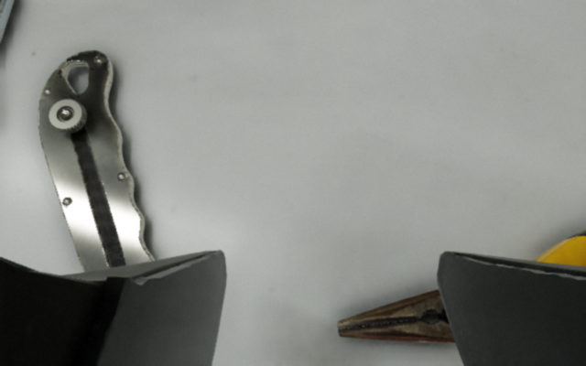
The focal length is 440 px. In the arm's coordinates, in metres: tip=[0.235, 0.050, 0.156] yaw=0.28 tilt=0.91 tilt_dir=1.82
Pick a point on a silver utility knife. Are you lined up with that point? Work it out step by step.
Silver utility knife: at (72, 152)
Going straight down, the gripper lands at: (311, 265)
Offset right in the picture: about -0.102 m
Offset up in the picture: about 0.047 m
Picture right, in the arm's axes = (cos(yaw), sin(yaw)) = (cos(0.28), sin(0.28)) = (0.961, 0.276)
Picture up, in the arm's axes = (-sin(yaw), cos(yaw)) = (-0.276, 0.961)
Move = offset right * picture right + offset up * picture up = -0.102 * (0.961, 0.276) + 0.047 * (-0.276, 0.961) = (-0.111, 0.017) m
Goal = tip + move = (0.235, 0.050) + (-0.111, 0.017) = (0.124, 0.067) m
Distance to move = sqrt((-0.111)^2 + 0.017^2) = 0.112 m
Lined up (within 0.02 m)? 0.112 >= 0.02, so no
